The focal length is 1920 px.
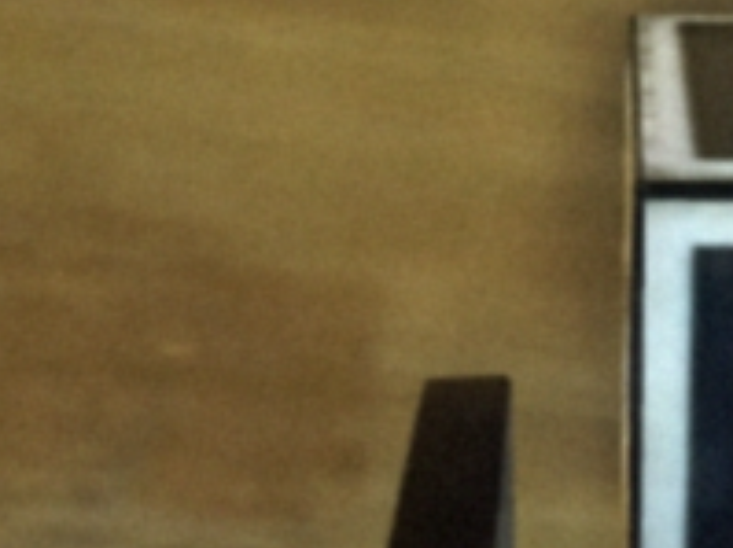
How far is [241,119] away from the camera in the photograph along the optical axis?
0.664ft

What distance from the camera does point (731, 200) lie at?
0.141 meters

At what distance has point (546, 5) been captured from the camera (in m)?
0.194

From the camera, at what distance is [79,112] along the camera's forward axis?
204mm

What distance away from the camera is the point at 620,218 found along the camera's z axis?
0.660 ft

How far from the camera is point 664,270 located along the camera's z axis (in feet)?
0.469

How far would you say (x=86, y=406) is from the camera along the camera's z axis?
216mm

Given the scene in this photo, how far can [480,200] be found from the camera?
202 mm

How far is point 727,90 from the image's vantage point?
16.5 centimetres
